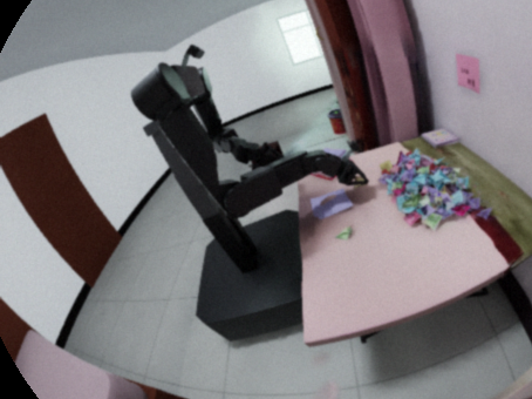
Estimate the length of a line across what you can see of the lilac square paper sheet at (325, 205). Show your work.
Real size ≈ 13.9 cm
Edge pixels: (313, 209), (349, 198)
Size in pixels = √((349 − 313)² + (209 − 198)²) = 38 px
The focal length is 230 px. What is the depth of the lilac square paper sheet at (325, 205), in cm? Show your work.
Distance from the camera = focal length × real size / size in pixels = 230 × 13.9 / 38 = 84.1 cm
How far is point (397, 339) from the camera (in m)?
0.76
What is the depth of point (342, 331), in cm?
44.3
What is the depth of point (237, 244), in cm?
92.3
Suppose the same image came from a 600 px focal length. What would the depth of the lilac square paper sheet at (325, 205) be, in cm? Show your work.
Distance from the camera = focal length × real size / size in pixels = 600 × 13.9 / 38 = 219.5 cm
